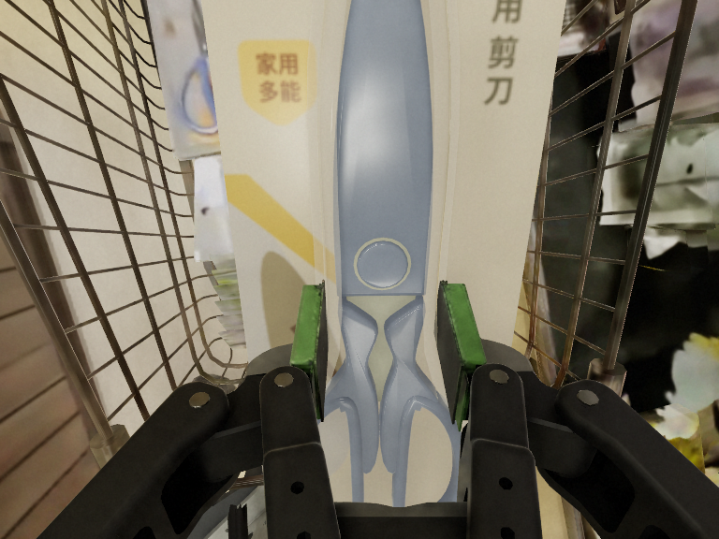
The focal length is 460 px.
Relative to the camera, point (554, 422) sits at a depth of 0.103 m.
By my estimate, point (506, 23) is 0.122 m from the camera.
The picture puts point (717, 182) at a depth of 0.670 m.
The estimated depth of point (395, 203) from the camera is 0.135 m.
The distance from the camera to point (199, 56) is 0.522 m.
The camera sees point (436, 452) at a depth of 0.186 m.
Point (112, 472) sits 0.089 m from the camera.
